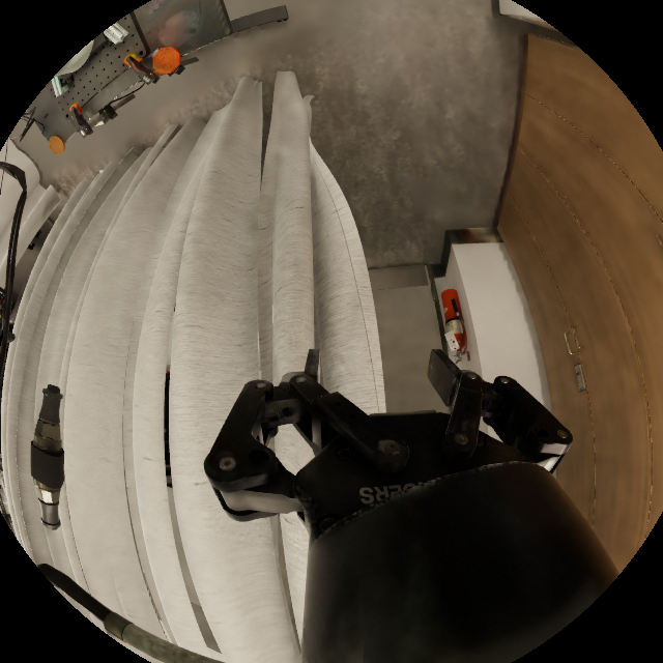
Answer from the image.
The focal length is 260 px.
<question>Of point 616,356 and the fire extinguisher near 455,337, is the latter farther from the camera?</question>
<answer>Yes.</answer>
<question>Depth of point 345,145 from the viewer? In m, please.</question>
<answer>1.170 meters.</answer>
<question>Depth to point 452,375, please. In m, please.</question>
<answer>0.131 meters.</answer>
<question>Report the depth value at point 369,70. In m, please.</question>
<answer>0.761 meters.</answer>
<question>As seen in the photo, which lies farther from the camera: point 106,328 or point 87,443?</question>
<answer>Point 106,328.</answer>
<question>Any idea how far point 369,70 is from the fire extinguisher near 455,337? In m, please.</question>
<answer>1.575 meters.</answer>
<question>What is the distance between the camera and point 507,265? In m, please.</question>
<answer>1.466 meters.</answer>
